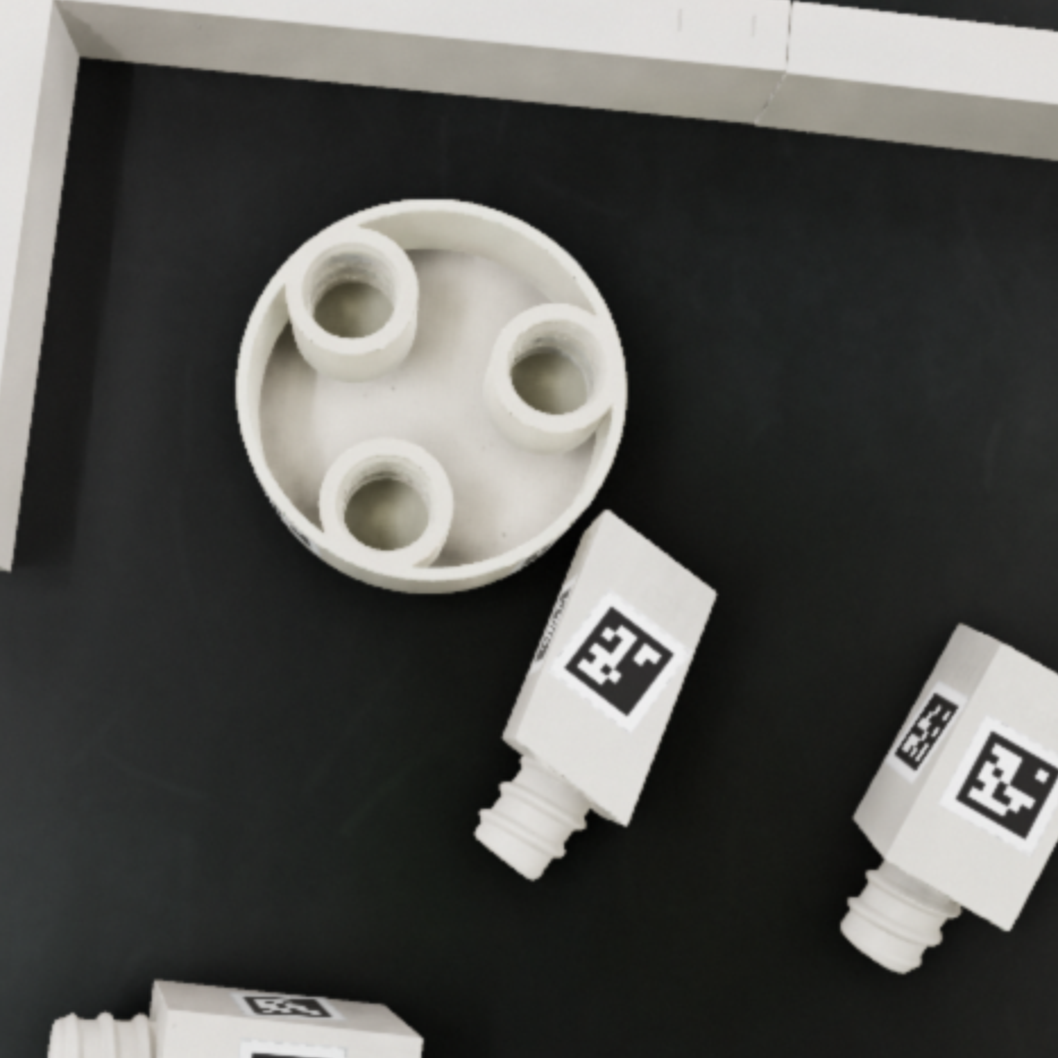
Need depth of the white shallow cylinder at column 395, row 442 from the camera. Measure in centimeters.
Somewhere near 31.6 centimeters.
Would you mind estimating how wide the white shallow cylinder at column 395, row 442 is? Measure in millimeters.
Around 100 millimeters across.
